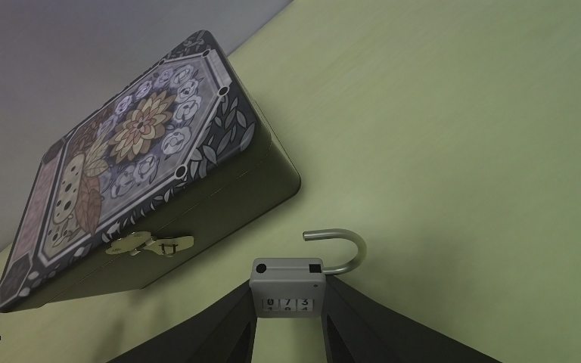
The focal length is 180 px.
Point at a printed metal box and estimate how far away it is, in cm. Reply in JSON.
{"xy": [223, 169], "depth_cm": 7.7}
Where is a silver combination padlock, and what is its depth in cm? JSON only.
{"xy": [283, 276], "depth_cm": 5.9}
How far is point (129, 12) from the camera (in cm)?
17.9
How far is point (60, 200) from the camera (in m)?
0.11
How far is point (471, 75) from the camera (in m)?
0.12
